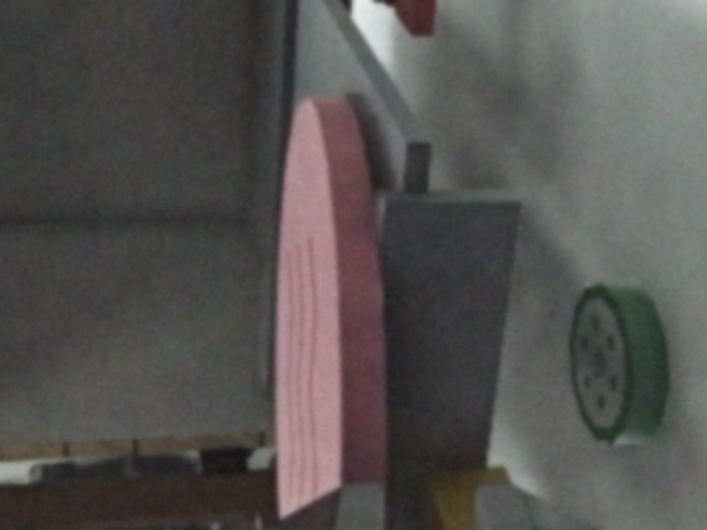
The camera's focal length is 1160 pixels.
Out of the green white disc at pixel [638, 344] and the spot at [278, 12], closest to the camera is the green white disc at pixel [638, 344].
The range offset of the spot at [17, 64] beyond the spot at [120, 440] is 10.4 cm.
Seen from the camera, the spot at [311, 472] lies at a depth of 24.4 cm.
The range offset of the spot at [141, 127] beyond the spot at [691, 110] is 28.1 cm.
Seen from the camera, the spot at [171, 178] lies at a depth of 53.3 cm.
